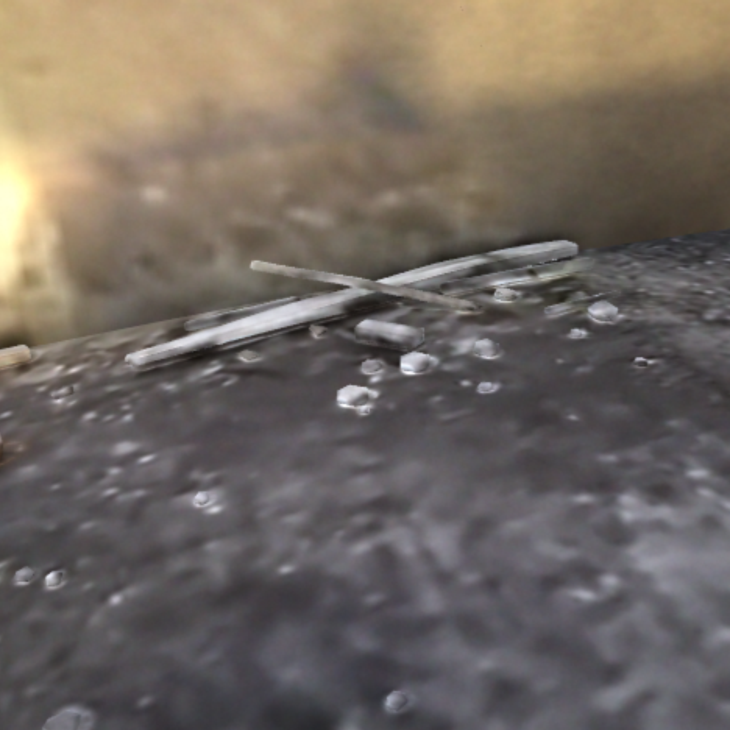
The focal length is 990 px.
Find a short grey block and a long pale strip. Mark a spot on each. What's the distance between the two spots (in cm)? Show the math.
Short grey block: pixel (379, 329), depth ≈ 40.7 cm
Long pale strip: pixel (322, 306), depth ≈ 43.9 cm
Offset across the image ≈ 2.4 cm
Depth offset = 43.9 - 40.7 = 3.2 cm
Total distance = √(offset across the image² + depth offset²) = √(2.4² + 3.2²) = 4.0 cm
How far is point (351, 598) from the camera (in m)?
0.261
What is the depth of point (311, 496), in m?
0.310
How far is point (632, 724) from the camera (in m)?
0.210
